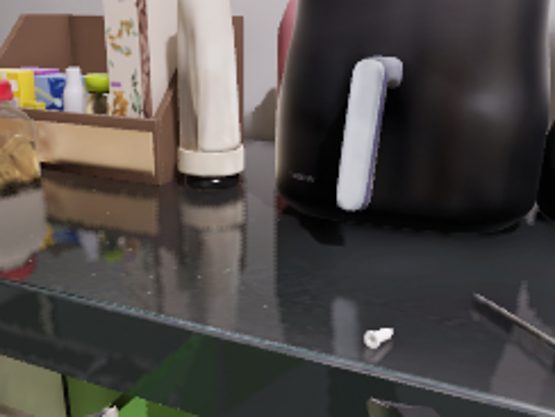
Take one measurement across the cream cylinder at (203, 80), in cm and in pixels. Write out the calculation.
Actual span ≈ 6.8 cm
Opposite edges: (177, 80), (236, 80)
Apparent span = 236 − 177 = 59 px
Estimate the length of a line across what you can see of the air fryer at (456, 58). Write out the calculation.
Actual span ≈ 23.4 cm
Opposite edges: (291, 40), (550, 69)
Apparent span = √((550 − 291)² + (69 − 40)²) = 261 px
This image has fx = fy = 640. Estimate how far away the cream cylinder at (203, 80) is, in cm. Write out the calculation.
Depth = focal length × actual span ÷ apparent span = 640 × 6.8 ÷ 59 = 73.8 cm
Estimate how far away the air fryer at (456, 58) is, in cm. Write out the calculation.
Depth = focal length × actual span ÷ apparent span = 640 × 23.4 ÷ 261 = 57.4 cm
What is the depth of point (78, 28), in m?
0.989
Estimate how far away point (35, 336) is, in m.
0.499
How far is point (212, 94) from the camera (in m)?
0.700
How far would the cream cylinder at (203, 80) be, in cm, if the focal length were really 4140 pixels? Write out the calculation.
Depth = focal length × actual span ÷ apparent span = 4140 × 6.8 ÷ 59 = 477.2 cm
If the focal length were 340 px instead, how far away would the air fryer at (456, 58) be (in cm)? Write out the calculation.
Depth = focal length × actual span ÷ apparent span = 340 × 23.4 ÷ 261 = 30.5 cm
